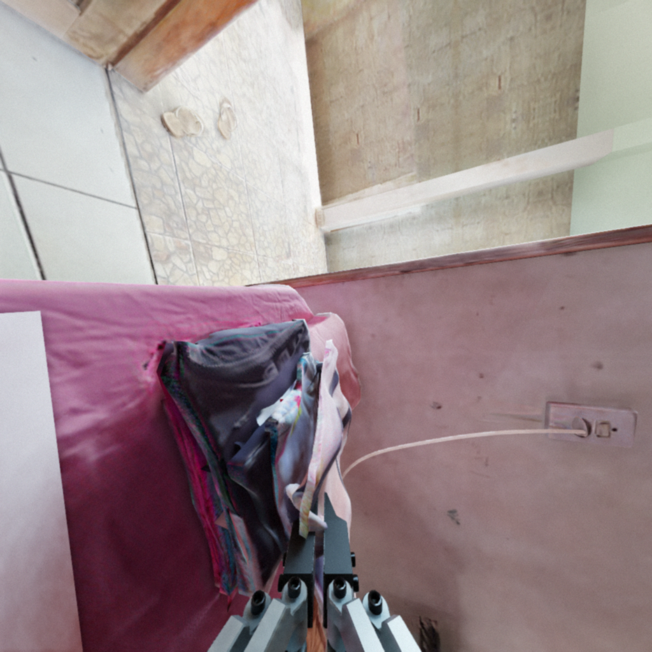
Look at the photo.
Input: Depth reading at the wall socket @ <598, 425>? Reply in plain English.
Output: Somewhere near 37.0 cm.
Input: How much is the distance from the cord @ <551, 430> to the folded black garment @ <256, 474>? Reply in plain English.
Output: My estimate is 51.6 cm.
Input: What is the distance between the camera and the folded clothes @ <237, 381>? Reply in plain English.
Output: Approximately 16.4 cm.
Input: Of the two, the beige flip flop @ <191, 123> and the cord @ <551, 430>, which is closest to the camera? Reply in plain English.
Output: The cord is nearer the lens.
Input: Is pixel <307, 505> further away from the camera than the folded black garment @ <256, 474>? Yes or no?
Output: No
Input: Judging from the image, how far is the wall socket @ <598, 425> from the beige flip flop @ <191, 123>? Reply in plain English.
Output: It comes to 166.3 cm.
